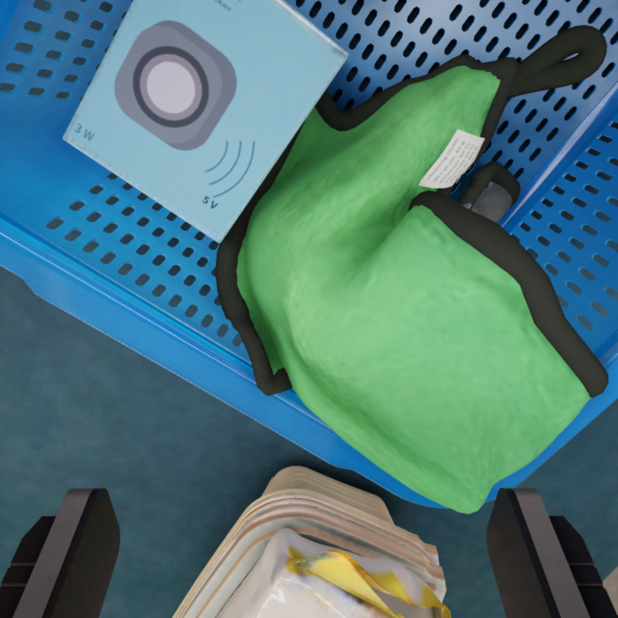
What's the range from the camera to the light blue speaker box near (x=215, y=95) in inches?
About 7.9 inches.
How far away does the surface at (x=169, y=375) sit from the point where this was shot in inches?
About 13.4 inches.
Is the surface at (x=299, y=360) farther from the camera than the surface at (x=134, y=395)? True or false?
False.
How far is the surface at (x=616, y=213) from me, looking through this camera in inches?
About 9.4 inches.
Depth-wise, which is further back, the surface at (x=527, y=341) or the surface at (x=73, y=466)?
The surface at (x=73, y=466).
